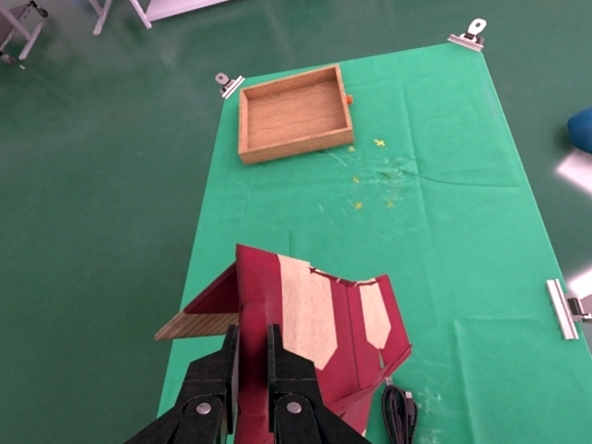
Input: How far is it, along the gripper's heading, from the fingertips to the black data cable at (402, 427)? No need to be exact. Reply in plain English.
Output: About 25 cm, forward only.
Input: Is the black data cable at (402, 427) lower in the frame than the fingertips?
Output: Yes.
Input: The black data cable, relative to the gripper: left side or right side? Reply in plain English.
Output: The black data cable? right.
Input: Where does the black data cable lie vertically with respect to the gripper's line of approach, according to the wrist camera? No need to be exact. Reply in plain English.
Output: Roughly 27 cm down.
